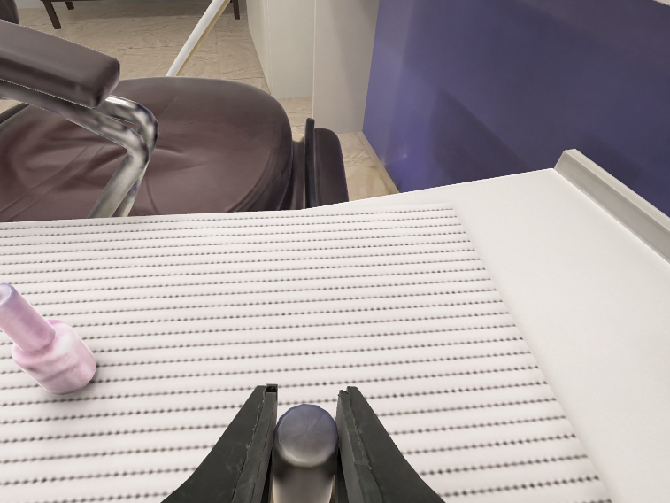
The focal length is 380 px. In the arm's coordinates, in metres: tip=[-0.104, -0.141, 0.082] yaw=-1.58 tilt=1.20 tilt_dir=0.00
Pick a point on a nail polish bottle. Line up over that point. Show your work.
Nail polish bottle: at (69, 371)
Spot straight below the gripper: (304, 496)
Gap right in the picture: about -0.120 m
Gap up in the picture: about 0.046 m
Picture right, in the arm's axes = (cos(yaw), sin(yaw)) = (cos(-1.58), sin(-1.58)) = (-0.009, -1.000)
Picture up, in the arm's axes = (-sin(yaw), cos(yaw)) = (1.000, -0.009)
Move = gap right * picture right + gap up * picture up = -0.120 * (-0.009, -1.000) + 0.046 * (1.000, -0.009) = (0.047, 0.120) m
Target = tip + move = (-0.104, -0.141) + (0.047, 0.120) = (-0.057, -0.021) m
Distance to move = sqrt(0.047^2 + 0.120^2) = 0.129 m
Already lined up (within 0.02 m)? 0.129 >= 0.02, so no
